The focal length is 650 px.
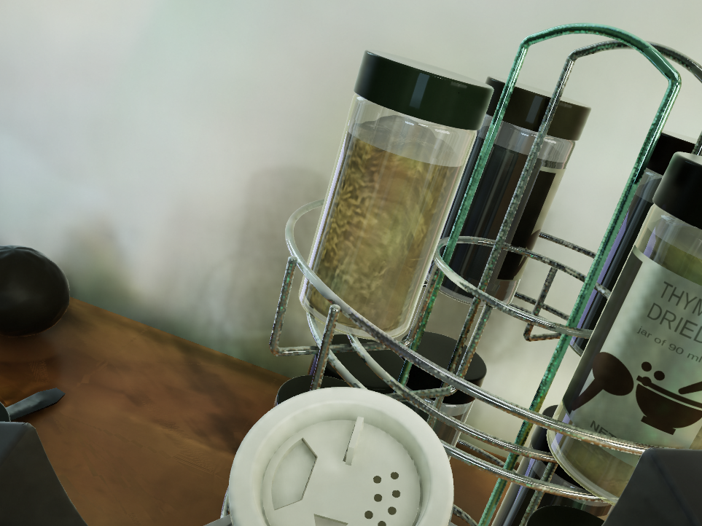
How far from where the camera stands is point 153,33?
0.40 m

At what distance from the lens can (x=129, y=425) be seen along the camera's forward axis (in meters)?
0.37

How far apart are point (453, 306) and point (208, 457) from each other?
0.574ft

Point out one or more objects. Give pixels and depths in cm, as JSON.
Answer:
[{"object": "wire spice rack", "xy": [670, 96], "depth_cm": 18.0}, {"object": "avocado", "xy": [39, 289], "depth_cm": 39.5}]

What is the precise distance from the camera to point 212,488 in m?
0.35

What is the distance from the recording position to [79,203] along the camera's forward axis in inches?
17.87

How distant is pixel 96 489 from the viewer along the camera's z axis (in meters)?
0.32

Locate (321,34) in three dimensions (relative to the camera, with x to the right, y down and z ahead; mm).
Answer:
(-17, -133, 380)

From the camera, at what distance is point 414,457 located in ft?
0.41

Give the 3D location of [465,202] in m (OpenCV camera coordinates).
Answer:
(0.042, -0.022, 0.240)

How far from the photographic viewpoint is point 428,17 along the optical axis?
365mm

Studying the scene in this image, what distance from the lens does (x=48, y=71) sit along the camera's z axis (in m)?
0.43

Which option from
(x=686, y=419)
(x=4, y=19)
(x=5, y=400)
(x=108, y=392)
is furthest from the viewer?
(x=4, y=19)

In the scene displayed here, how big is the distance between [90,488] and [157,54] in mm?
256

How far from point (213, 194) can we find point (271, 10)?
4.79 inches

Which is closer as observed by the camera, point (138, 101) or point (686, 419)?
point (686, 419)

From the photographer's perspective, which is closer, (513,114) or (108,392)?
(513,114)

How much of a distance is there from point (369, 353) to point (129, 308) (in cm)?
24.4
